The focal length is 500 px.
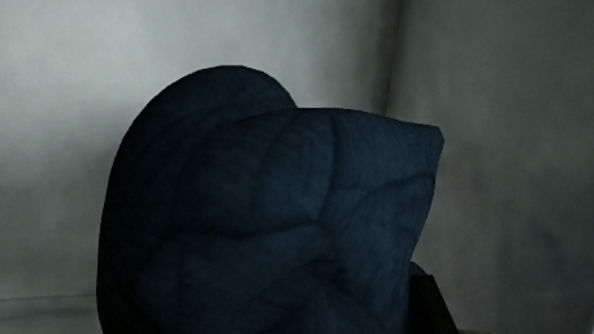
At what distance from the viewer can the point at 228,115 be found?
13.1 centimetres

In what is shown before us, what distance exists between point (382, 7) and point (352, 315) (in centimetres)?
17.2

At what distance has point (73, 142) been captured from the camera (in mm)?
249

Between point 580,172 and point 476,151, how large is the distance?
52 mm

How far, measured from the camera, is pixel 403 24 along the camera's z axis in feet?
0.843

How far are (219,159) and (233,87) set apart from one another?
30 mm

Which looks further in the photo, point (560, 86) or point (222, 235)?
point (560, 86)

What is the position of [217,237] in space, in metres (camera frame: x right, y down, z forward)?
(-0.017, 0.015, 0.108)

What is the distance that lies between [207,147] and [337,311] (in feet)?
0.189

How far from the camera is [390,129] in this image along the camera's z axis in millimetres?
153

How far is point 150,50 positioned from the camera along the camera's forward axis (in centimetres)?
24.0

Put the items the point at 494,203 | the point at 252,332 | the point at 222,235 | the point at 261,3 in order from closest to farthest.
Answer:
the point at 222,235 < the point at 252,332 < the point at 494,203 < the point at 261,3

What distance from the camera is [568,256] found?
15.3 cm

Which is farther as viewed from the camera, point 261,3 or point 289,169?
point 261,3

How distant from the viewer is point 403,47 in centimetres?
25.8

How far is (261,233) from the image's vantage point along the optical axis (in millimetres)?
111

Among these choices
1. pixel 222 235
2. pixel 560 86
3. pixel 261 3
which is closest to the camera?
pixel 222 235

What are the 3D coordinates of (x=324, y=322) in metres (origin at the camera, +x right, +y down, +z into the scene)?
(0.007, 0.042, 0.135)

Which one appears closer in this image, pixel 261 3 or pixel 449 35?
pixel 449 35

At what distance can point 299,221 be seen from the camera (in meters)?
0.116

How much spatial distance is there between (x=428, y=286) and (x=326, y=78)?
13.6cm

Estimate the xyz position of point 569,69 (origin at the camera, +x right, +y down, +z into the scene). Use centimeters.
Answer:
(8.3, -3.0, 15.2)

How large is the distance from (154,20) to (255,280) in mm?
162
